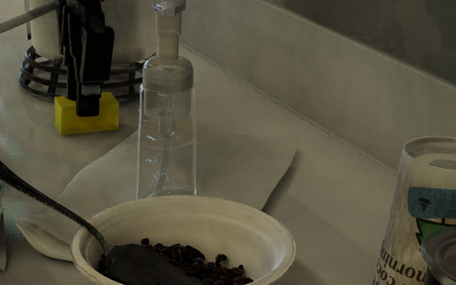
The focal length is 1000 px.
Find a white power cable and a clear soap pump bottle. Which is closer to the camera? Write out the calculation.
White power cable: pixel (38, 11), depth ~ 105.7 cm
Clear soap pump bottle: pixel (160, 124), depth ~ 83.3 cm
Depths: 83.3 < 105.7
Closer to the camera: clear soap pump bottle
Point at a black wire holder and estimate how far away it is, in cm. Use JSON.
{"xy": [30, 76], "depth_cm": 114.2}
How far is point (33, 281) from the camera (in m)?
0.76
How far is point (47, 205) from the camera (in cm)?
71.3
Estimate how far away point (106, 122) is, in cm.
104.6
